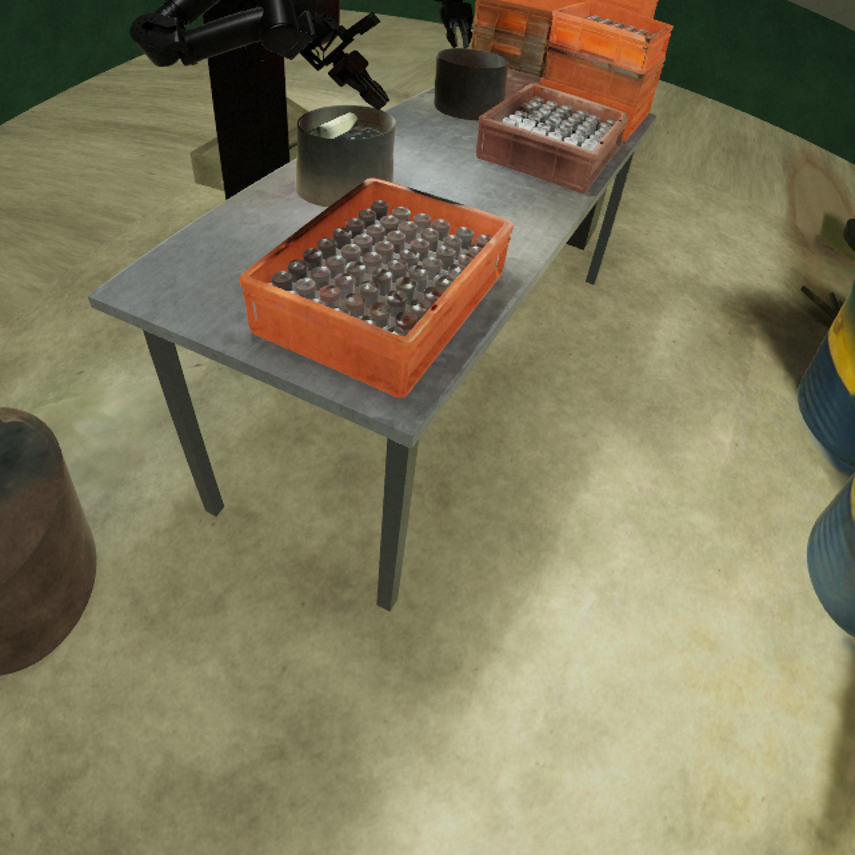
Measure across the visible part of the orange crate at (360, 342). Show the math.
Physical size ~ 33.4 cm
Edge pixels: (289, 236), (468, 316)
Size in the image = sqrt((468 - 289)**2 + (316 - 236)**2) = 196 px
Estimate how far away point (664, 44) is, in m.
1.563
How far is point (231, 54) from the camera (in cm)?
141.7
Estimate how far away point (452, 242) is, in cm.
104.1
